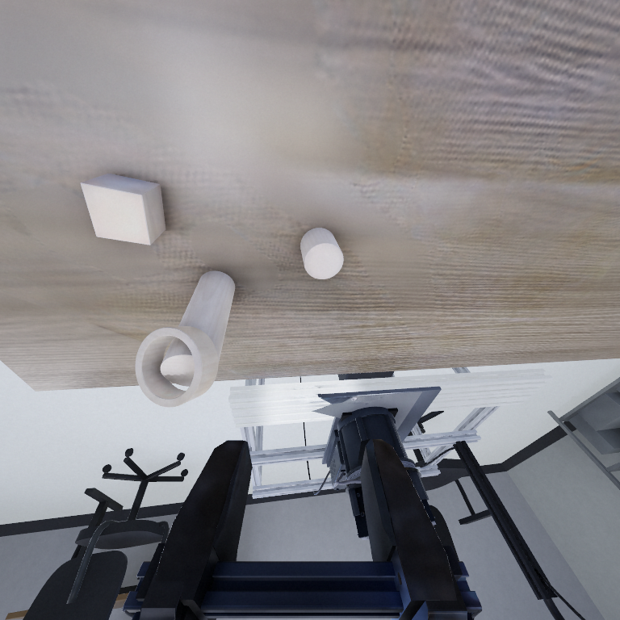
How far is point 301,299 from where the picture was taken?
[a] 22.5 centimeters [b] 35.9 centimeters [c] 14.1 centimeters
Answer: [a] 22.5 centimeters
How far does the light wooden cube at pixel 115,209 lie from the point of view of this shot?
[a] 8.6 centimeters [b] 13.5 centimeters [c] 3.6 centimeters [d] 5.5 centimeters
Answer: [b] 13.5 centimeters
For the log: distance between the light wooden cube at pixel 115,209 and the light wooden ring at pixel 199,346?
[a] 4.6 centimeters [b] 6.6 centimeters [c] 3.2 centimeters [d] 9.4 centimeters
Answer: [d] 9.4 centimeters
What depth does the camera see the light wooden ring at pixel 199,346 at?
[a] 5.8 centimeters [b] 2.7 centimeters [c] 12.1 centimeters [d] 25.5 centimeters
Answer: [c] 12.1 centimeters
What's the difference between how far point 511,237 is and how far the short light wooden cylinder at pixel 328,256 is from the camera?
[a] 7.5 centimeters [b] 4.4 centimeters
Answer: [b] 4.4 centimeters
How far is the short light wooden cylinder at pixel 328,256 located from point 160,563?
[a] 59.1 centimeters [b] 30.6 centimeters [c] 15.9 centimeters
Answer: [c] 15.9 centimeters
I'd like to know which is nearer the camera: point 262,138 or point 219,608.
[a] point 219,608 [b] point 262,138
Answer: [a] point 219,608
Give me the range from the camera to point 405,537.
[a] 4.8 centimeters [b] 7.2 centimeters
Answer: [b] 7.2 centimeters
